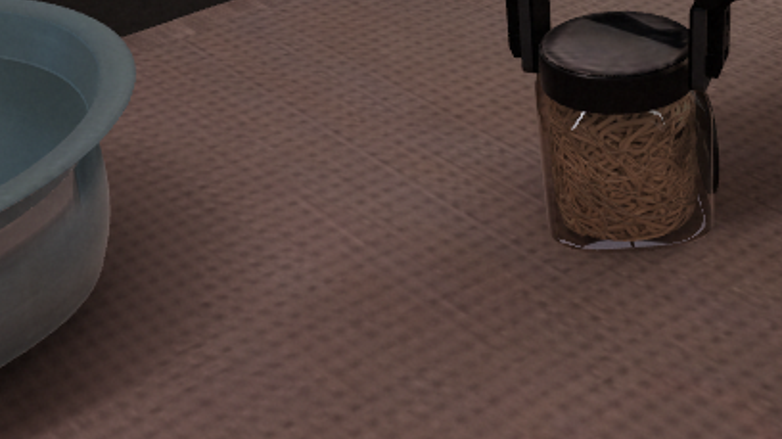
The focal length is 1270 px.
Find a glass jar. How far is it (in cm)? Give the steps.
Pixel: (666, 173)
Opposite edges: (540, 162), (718, 162)
Size in the image = 718 − 540 = 178 px
Actual size ≈ 7.8 cm
Depth = focal length × actual size / size in the image = 1270 × 7.8 / 178 = 55.7 cm
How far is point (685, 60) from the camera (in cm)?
53.1
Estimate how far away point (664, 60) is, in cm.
52.9
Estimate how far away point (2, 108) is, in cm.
60.6
